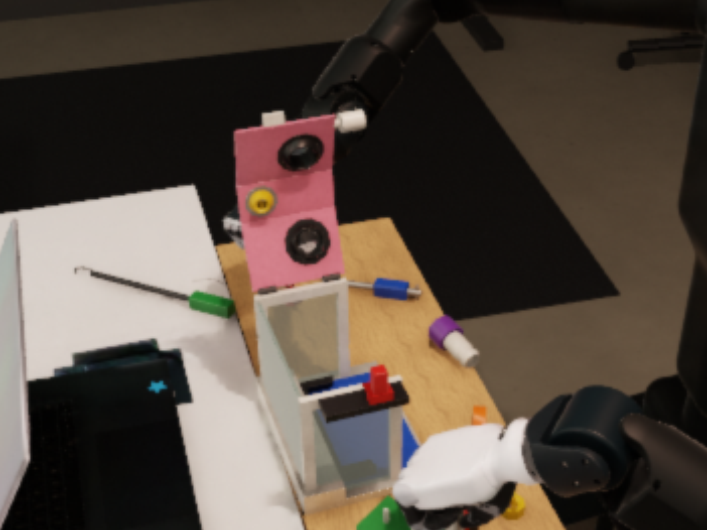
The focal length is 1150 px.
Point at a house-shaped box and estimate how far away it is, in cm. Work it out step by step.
Location: (323, 450)
Edges: (288, 121), (353, 503)
Apparent span = √((353 - 288)² + (503 - 121)²) = 387 px
True span ≈ 39.8 cm
Depth = focal length × true span / apparent span = 1150 × 39.8 / 387 = 118.3 cm
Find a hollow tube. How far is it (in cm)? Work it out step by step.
Location: (456, 343)
Edges: (435, 322), (477, 364)
Apparent span = √((477 - 435)² + (364 - 322)²) = 59 px
True span ≈ 7.1 cm
Depth = focal length × true span / apparent span = 1150 × 7.1 / 59 = 138.4 cm
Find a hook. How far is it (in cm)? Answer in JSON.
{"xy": [208, 301], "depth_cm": 145.0}
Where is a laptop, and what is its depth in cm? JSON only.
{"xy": [31, 478], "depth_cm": 121.4}
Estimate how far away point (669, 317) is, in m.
2.655
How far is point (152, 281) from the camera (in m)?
1.525
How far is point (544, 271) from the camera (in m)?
2.801
